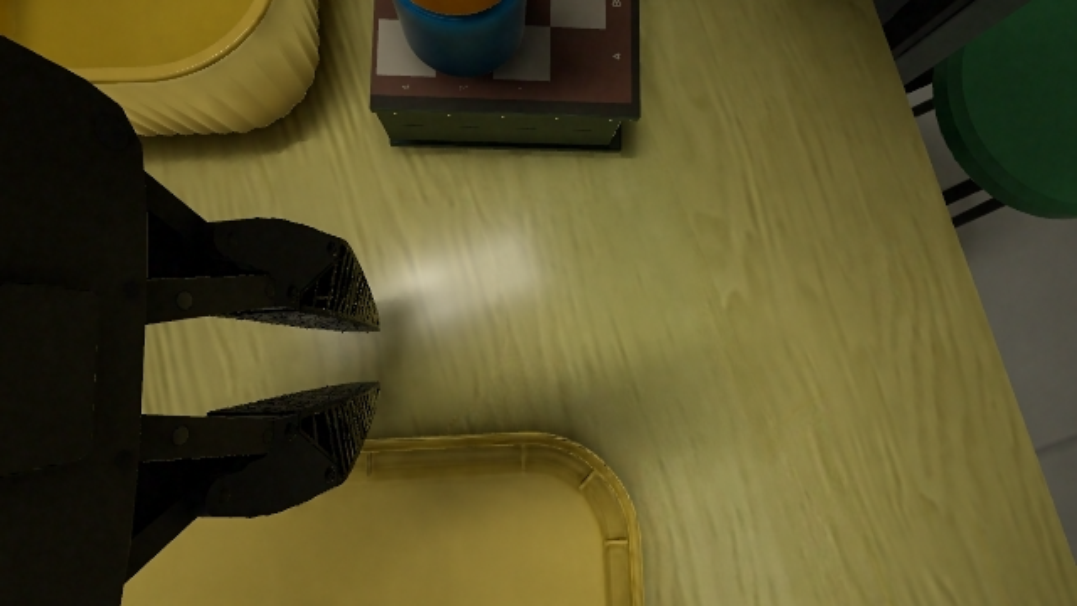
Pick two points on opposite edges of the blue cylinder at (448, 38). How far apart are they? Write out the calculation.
Actual size ≈ 4.8 cm
Edge pixels: (405, 38), (521, 38)
Apparent size = 521 - 405 = 116 px
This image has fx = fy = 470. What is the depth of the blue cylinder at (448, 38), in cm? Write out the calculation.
Distance = focal length * actual size / apparent size = 470 * 4.8 / 116 = 19.4 cm
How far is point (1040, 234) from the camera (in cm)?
107.8
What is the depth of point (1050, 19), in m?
0.601
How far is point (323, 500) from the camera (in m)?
0.219
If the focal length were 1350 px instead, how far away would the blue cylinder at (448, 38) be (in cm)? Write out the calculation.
Distance = focal length * actual size / apparent size = 1350 * 4.8 / 116 = 55.9 cm
